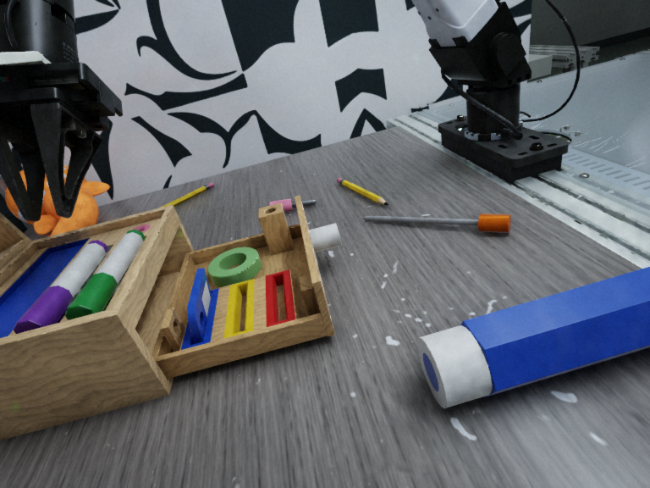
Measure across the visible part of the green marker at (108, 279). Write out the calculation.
Physical span ≈ 1.8 cm
Opposite edges: (98, 271), (117, 285)
Span in pixels = √((117 - 98)² + (285 - 271)²) = 24 px
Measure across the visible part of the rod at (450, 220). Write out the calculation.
Physical span ≈ 15.1 cm
Opposite edges: (363, 218), (511, 223)
Span in pixels = √((511 - 363)² + (223 - 218)²) = 148 px
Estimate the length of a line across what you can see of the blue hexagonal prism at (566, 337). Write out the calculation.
Physical span ≈ 4.2 cm
Opposite edges: (554, 294), (576, 369)
Span in pixels = √((576 - 554)² + (369 - 294)²) = 78 px
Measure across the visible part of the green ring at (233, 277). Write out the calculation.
Physical span ≈ 4.9 cm
Opposite edges: (208, 273), (259, 259)
Span in pixels = √((259 - 208)² + (273 - 259)²) = 53 px
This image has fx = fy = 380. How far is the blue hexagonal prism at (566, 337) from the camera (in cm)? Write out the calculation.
Depth = focal length × physical span / span in pixels = 380 × 4.2 / 78 = 20.5 cm
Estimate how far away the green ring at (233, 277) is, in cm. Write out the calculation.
Depth = focal length × physical span / span in pixels = 380 × 4.9 / 53 = 35.1 cm
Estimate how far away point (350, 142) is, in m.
0.70
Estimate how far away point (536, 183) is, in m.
0.42
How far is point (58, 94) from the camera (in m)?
0.26
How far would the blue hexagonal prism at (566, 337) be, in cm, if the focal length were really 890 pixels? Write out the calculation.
Depth = focal length × physical span / span in pixels = 890 × 4.2 / 78 = 47.9 cm
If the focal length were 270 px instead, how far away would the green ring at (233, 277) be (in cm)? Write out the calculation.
Depth = focal length × physical span / span in pixels = 270 × 4.9 / 53 = 25.0 cm
